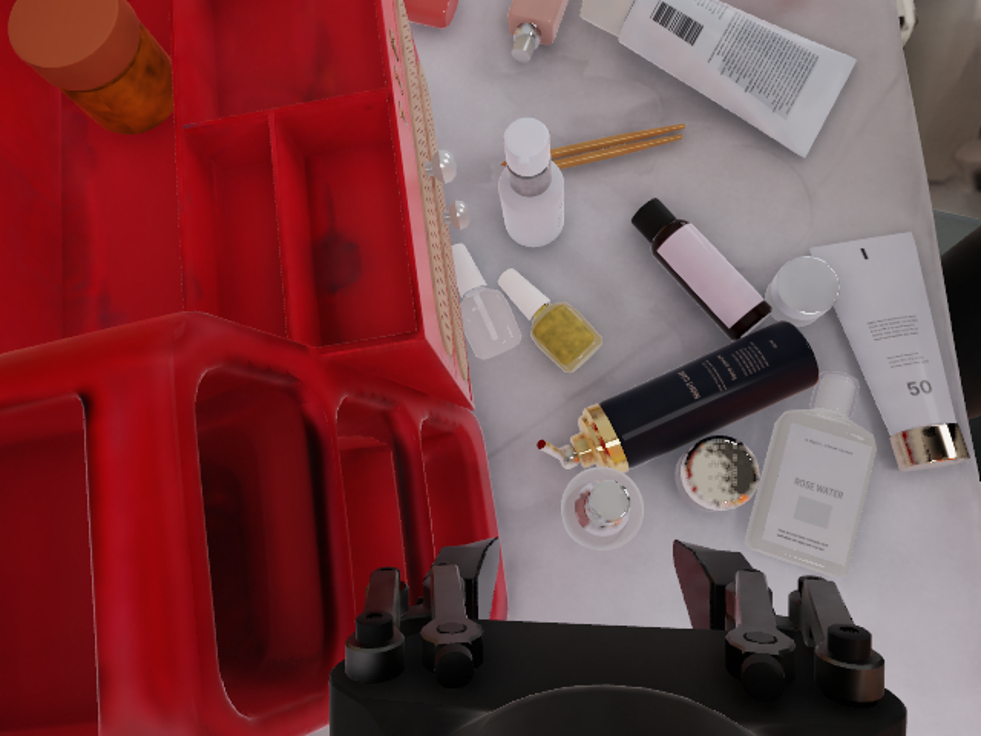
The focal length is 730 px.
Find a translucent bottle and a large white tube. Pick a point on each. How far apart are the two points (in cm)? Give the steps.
Translucent bottle: pixel (817, 496), depth ~ 39.9 cm
Large white tube: pixel (788, 97), depth ~ 46.7 cm
Offset across the image ~ 24.3 cm
Depth offset = 46.7 - 39.9 = 6.8 cm
Straight-line distance = sqrt(offset across the image**2 + depth offset**2) = sqrt(24.3**2 + 6.8**2) = 25.2 cm
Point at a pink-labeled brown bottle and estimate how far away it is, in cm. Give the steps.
Location: (715, 284)
Edges: (662, 230), (755, 327)
Apparent size = sqrt((755 - 662)**2 + (327 - 230)**2) = 134 px
Real size ~ 8.0 cm
Depth = focal length * real size / apparent size = 730 * 8.0 / 134 = 43.6 cm
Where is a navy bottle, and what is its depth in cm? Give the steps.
Location: (722, 377)
Edges: (616, 435), (810, 347)
Apparent size = sqrt((810 - 616)**2 + (435 - 347)**2) = 213 px
Real size ~ 11.7 cm
Depth = focal length * real size / apparent size = 730 * 11.7 / 213 = 40.1 cm
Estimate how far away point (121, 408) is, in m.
0.202
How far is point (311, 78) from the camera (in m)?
0.348
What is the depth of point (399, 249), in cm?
32.3
